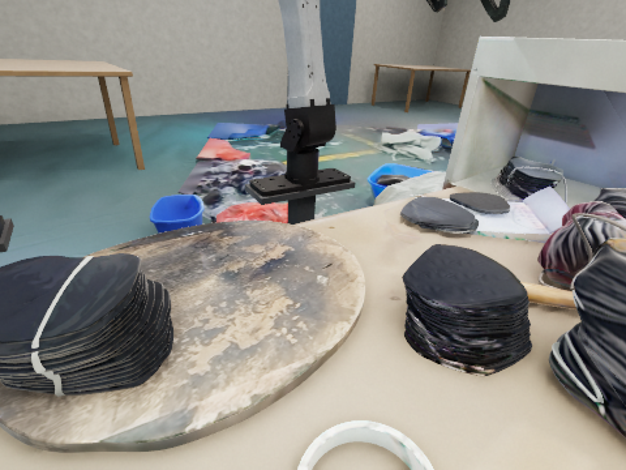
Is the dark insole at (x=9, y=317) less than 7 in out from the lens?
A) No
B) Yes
A
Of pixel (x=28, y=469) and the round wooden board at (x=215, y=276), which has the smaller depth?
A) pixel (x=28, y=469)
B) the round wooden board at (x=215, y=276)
A
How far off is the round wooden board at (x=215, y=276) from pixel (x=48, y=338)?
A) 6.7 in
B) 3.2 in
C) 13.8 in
A
